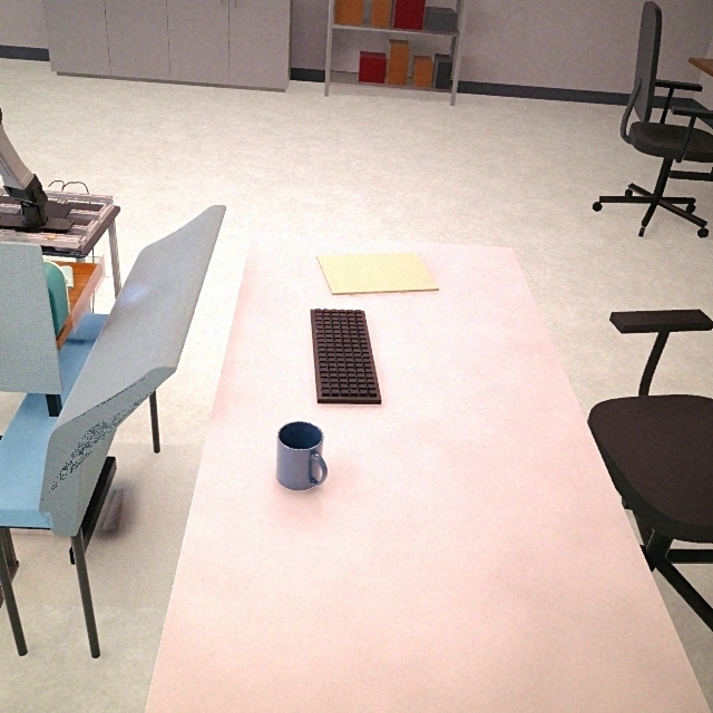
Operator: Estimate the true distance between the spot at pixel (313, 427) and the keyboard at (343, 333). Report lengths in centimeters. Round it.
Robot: about 44 centimeters
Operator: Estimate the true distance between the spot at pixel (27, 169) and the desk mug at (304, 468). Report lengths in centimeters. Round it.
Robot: about 128 centimeters
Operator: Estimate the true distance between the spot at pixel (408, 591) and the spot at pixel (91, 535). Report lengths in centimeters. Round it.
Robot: about 128 centimeters
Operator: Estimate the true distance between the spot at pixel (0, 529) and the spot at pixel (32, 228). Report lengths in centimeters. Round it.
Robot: about 82 centimeters
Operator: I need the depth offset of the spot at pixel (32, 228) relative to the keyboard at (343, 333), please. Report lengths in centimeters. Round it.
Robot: about 41 centimeters
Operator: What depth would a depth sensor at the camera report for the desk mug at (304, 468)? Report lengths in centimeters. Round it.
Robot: about 131 centimeters
